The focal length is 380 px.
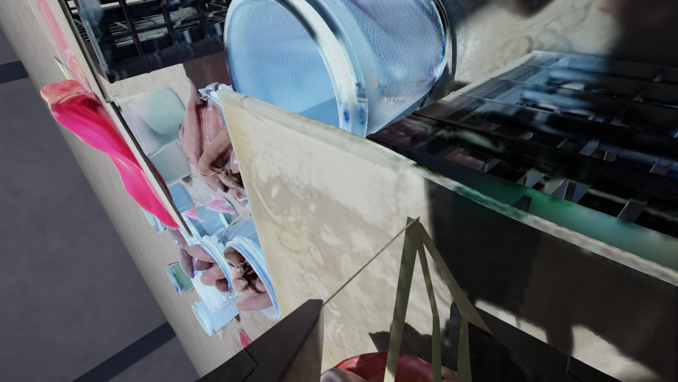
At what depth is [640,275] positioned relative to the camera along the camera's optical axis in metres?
0.10

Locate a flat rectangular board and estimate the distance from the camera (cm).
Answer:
[65,37], 58.9 cm

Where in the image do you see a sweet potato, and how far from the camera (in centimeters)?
(223,153), 56.0 centimeters

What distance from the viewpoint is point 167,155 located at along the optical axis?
4.893 feet

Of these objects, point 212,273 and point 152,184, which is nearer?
point 152,184

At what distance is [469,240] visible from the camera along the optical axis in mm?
145

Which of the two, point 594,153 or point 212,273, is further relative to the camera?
point 212,273

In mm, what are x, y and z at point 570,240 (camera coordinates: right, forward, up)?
(70, 115, -15)

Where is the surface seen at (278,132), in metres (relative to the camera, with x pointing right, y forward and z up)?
(-0.034, 0.215, 0.033)

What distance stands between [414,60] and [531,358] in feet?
1.30

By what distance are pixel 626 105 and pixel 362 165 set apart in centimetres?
21.6

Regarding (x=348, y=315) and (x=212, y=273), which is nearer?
(x=348, y=315)

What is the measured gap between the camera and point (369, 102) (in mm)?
382

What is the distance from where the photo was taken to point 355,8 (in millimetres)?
376

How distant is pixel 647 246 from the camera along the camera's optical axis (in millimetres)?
158

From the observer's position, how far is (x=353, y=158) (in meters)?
0.18

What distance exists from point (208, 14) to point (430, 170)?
1.997 feet

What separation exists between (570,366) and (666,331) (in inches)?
2.53

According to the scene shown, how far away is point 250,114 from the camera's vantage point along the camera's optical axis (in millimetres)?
229
